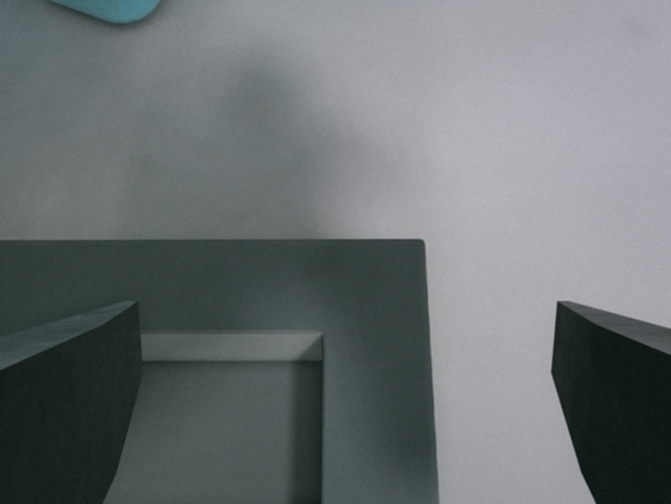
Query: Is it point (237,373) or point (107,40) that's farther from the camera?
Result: point (107,40)
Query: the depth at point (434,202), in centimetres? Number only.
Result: 25
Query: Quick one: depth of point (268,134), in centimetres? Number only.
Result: 26
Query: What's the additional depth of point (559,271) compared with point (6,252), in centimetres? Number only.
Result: 9
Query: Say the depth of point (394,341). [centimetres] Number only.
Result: 14
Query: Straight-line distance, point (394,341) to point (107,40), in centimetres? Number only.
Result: 19
